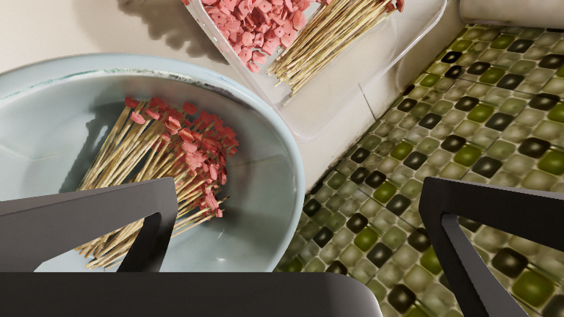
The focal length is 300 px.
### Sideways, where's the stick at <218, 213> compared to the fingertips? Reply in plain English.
The side offset from the fingertips to the stick at <218, 213> works out to 9.0 centimeters left.

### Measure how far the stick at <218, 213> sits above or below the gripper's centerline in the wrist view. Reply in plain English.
In the end effector frame, the vertical misalignment between the approach axis and the stick at <218, 213> is 16.7 centimeters down.

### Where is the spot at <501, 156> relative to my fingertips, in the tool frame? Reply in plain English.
Measured from the fingertips in the gripper frame, the spot at <501, 156> lies 28.3 centimeters right, 9.8 centimeters down and 26.9 centimeters forward.

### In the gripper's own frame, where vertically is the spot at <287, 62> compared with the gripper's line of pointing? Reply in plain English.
The end-effector-frame vertical offset from the gripper line to the spot at <287, 62> comes out to 1.7 centimeters up.

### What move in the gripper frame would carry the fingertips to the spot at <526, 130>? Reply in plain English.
In the end effector's own frame, reaching the spot at <526, 130> takes a move of 31.8 centimeters right, 6.7 centimeters down and 28.4 centimeters forward.

